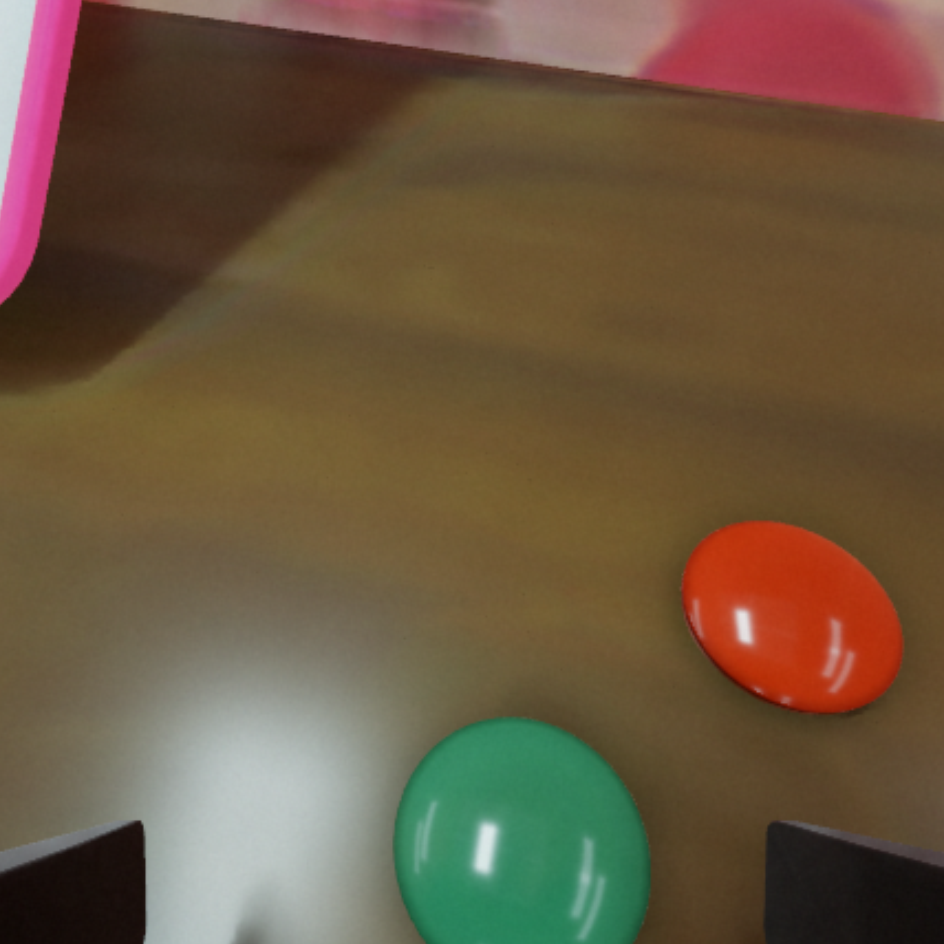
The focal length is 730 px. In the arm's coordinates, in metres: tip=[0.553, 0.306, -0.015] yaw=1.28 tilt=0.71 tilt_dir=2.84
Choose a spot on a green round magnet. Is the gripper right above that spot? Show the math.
Green round magnet: at (530, 909)
Spot straight below the gripper: (442, 911)
Error right in the picture: about 0.012 m
Error up in the picture: about -0.001 m
Picture right, in the arm's axes = (cos(yaw), sin(yaw)) = (cos(1.28), sin(1.28)) = (0.287, 0.958)
Picture up, in the arm's axes = (-sin(yaw), cos(yaw)) = (-0.958, 0.287)
Move = error right * picture right + error up * picture up = 0.012 * (0.287, 0.958) + (-0.001) * (-0.958, 0.287) = (0.004, 0.011) m
Target = tip + move = (0.553, 0.306) + (0.004, 0.011) = (0.557, 0.317) m
Length of the move = sqrt(0.004^2 + 0.011^2) = 0.012 m
Lined up (within 0.02 m)? 0.012 < 0.02, so yes
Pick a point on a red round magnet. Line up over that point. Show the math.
Red round magnet: at (843, 649)
Spot straight below the gripper: (442, 911)
Error right in the picture: about 0.071 m
Error up in the picture: about 0.039 m
Picture right, in the arm's axes = (cos(yaw), sin(yaw)) = (cos(1.28), sin(1.28)) = (0.287, 0.958)
Picture up, in the arm's axes = (-sin(yaw), cos(yaw)) = (-0.958, 0.287)
Move = error right * picture right + error up * picture up = 0.071 * (0.287, 0.958) + 0.039 * (-0.958, 0.287) = (-0.017, 0.079) m
Target = tip + move = (0.553, 0.306) + (-0.017, 0.079) = (0.536, 0.385) m
Length of the move = sqrt((-0.017)^2 + 0.079^2) = 0.081 m
Lined up to begin with (within 0.02 m)? 0.081 >= 0.02, so no
